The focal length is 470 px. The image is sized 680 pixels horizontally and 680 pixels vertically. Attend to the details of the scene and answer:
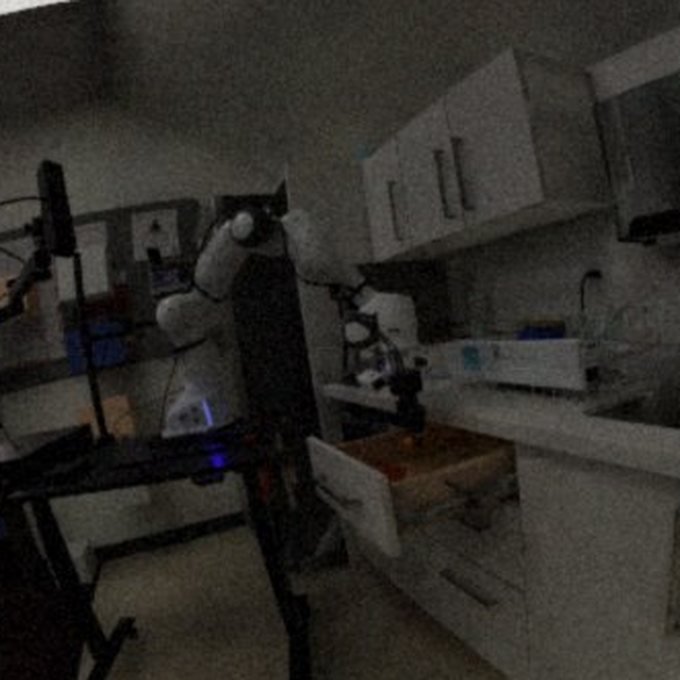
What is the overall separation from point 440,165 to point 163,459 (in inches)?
46.80

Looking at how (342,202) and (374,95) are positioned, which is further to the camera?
(342,202)

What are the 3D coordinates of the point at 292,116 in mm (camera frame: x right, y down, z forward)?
(-268, -1099, 2168)

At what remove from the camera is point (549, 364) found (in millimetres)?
914

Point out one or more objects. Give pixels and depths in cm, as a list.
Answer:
- cabinet door [502, 183]: 119.5 cm
- drawer [483, 627]: 107.3 cm
- white wire dish rack [492, 366]: 112.9 cm

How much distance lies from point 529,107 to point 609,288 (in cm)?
59.1

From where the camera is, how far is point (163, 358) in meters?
2.64

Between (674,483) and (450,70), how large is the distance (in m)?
1.51

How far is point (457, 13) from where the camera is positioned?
121.0 cm

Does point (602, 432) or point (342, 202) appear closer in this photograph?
point (602, 432)

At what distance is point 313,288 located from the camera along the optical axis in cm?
193.7

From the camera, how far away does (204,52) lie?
1.86m

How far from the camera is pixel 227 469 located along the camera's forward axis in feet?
3.51

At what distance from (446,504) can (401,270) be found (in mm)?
1080

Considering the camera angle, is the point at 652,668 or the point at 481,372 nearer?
the point at 652,668

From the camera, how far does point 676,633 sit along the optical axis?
50.7 centimetres

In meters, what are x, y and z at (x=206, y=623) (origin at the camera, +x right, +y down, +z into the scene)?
(-0.613, 1.150, 1.693)

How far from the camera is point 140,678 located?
1.33 meters
